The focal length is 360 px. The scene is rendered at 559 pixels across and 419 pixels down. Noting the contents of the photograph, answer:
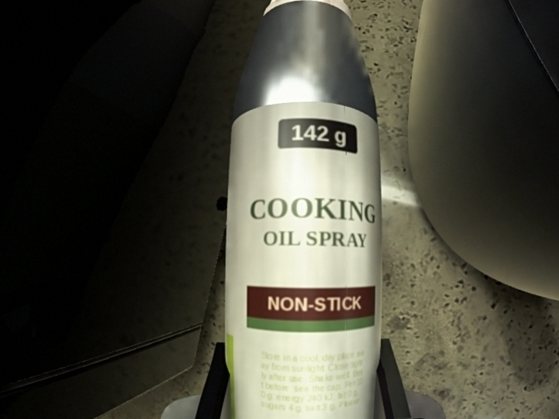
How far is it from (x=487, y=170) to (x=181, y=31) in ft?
0.369

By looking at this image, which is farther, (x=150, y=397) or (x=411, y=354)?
(x=150, y=397)

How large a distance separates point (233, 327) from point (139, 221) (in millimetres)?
52

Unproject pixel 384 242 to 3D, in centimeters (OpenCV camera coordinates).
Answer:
(6.1, 1.9, 20.4)

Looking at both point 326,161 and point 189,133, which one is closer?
point 326,161

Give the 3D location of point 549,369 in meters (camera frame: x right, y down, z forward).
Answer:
(0.168, 0.098, 0.166)

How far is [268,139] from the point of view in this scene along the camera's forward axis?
0.105 m

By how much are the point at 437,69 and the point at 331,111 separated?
0.154 ft

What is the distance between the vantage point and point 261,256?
3.94 inches

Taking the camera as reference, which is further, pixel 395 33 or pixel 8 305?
pixel 395 33

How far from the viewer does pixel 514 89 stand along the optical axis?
6.3cm

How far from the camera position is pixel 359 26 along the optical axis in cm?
22.6

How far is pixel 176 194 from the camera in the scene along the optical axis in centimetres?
14.4

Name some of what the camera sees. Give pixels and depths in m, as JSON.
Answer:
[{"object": "cooking spray can", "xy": [306, 63], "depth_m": 0.107}]

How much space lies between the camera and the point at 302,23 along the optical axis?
0.373ft

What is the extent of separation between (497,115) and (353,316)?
66 millimetres

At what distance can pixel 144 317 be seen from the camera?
0.138 m

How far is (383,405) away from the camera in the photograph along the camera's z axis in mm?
90
